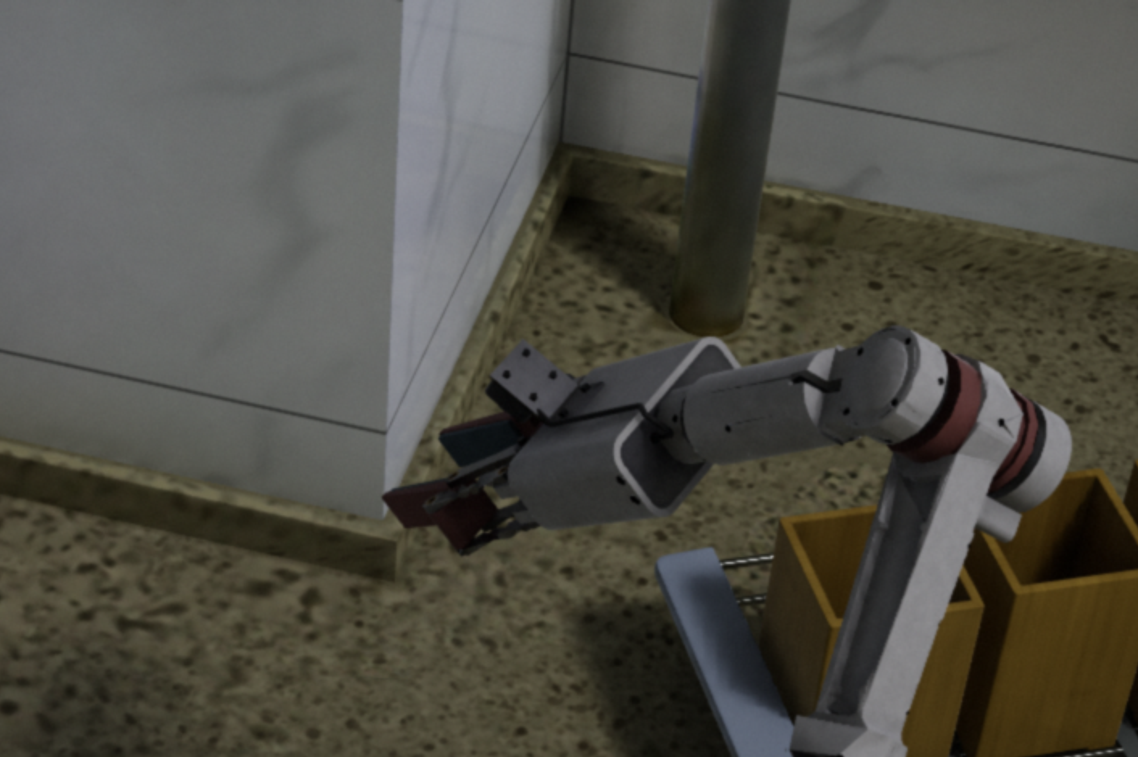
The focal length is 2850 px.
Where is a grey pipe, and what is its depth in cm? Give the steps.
Location: (742, 131)
Endpoints: (688, 160), (765, 171)
Size in pixels = √((765 - 688)² + (171 - 160)²) = 78 px
Physical size ≈ 5.0 cm
Depth = focal length × physical size / size in pixels = 2850 × 5.0 / 78 = 182.7 cm
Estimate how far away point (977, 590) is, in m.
1.564
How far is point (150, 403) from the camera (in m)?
1.729
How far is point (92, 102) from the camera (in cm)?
159.2
